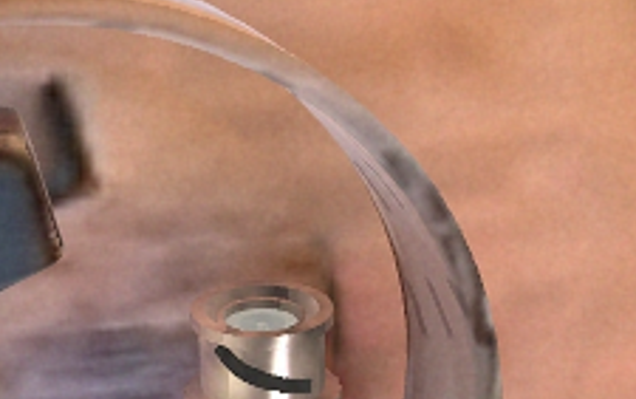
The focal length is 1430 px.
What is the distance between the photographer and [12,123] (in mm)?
118

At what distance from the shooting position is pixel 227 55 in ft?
0.364

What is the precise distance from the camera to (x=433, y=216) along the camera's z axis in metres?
0.121

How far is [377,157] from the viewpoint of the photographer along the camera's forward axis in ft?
0.386

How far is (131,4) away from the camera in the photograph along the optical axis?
10.7cm

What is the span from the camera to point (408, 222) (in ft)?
0.417

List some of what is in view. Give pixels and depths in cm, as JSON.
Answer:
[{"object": "silver bnc connector", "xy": [264, 352], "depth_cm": 12.5}, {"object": "clear adhesive tape roll", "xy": [448, 309], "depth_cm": 12.9}]

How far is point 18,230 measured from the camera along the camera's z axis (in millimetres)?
116
